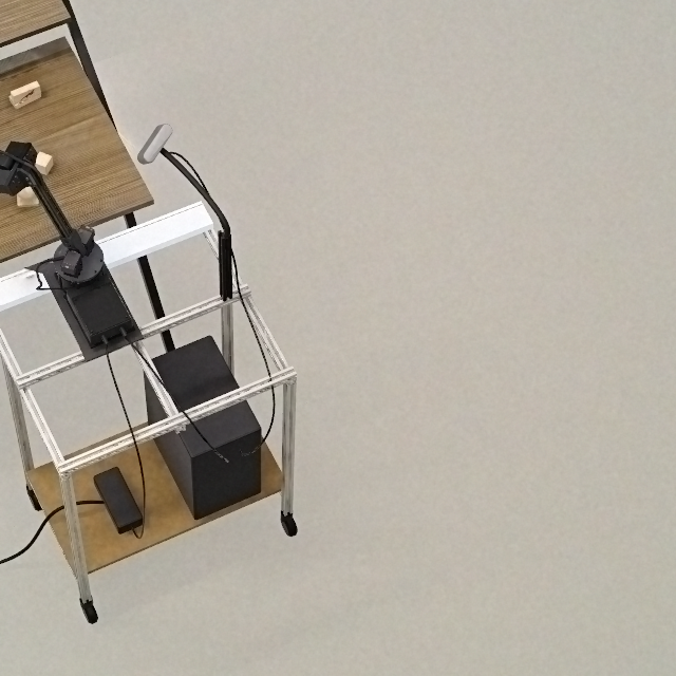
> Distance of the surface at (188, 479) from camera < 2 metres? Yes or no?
no
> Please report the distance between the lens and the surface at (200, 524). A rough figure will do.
The surface at (200, 524) sits about 4.8 metres away.
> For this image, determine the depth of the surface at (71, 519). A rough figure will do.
About 4.5 metres.
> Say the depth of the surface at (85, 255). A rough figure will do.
Somewhere near 4.4 metres.
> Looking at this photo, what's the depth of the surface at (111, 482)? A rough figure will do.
The surface at (111, 482) sits about 4.8 metres away.
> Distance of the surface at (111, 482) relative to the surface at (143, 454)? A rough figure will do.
Somewhere around 0.1 metres.
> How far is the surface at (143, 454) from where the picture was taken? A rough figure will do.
4.9 metres, roughly.
